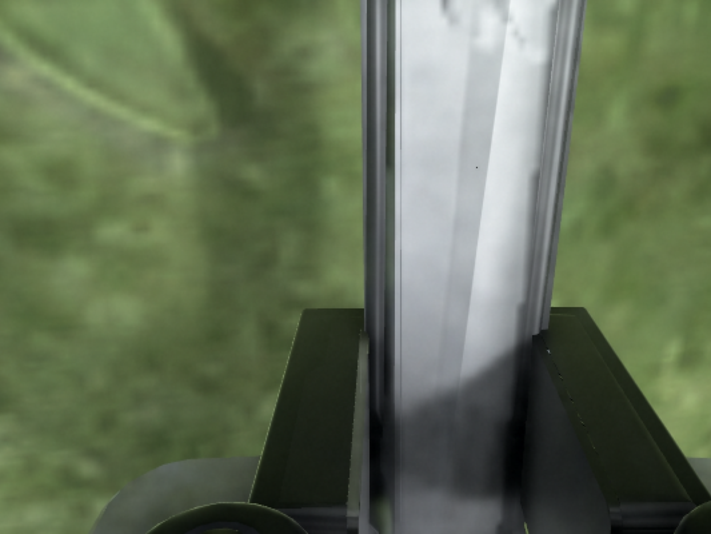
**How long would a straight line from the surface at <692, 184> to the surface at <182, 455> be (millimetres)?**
About 113 mm.

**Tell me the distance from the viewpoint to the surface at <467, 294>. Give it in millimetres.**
About 71 mm.

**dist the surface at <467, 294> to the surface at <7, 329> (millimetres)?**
About 88 mm.

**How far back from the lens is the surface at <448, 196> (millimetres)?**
About 68 mm.

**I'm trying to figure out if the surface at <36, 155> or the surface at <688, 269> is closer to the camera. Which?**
The surface at <36, 155>.

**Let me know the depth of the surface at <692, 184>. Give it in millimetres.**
About 137 mm.

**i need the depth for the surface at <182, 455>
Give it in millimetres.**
About 137 mm.

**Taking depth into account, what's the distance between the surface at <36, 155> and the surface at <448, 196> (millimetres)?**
About 76 mm.

